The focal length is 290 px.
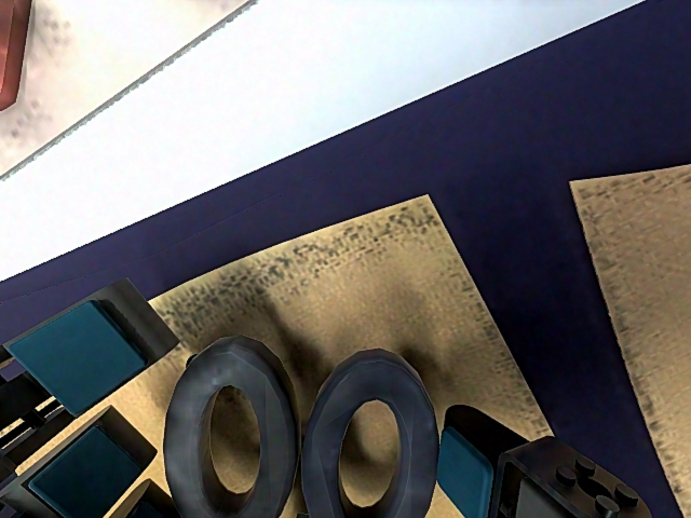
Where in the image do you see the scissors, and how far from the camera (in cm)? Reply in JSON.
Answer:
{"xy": [181, 462], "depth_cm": 10.5}

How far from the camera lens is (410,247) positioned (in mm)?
121

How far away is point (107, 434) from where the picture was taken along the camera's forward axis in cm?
9.6

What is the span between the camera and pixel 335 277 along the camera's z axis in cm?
12.3

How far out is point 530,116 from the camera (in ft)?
0.38

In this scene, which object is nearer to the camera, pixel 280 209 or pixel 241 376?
pixel 241 376

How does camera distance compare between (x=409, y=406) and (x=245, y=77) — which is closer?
(x=409, y=406)

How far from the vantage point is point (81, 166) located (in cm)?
12.9

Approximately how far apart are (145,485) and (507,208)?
179 millimetres

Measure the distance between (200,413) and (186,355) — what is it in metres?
0.03

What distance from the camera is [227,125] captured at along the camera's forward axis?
124 millimetres

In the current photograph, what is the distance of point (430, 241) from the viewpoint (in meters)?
0.12

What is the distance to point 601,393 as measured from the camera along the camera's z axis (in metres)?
0.13

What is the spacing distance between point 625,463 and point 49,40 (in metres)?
0.31

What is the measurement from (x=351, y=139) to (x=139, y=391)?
14.6 cm

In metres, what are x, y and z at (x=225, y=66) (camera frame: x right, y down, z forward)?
(-0.050, -0.080, 0.121)

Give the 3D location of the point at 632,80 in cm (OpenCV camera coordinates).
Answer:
(11.1, -6.9, 11.2)
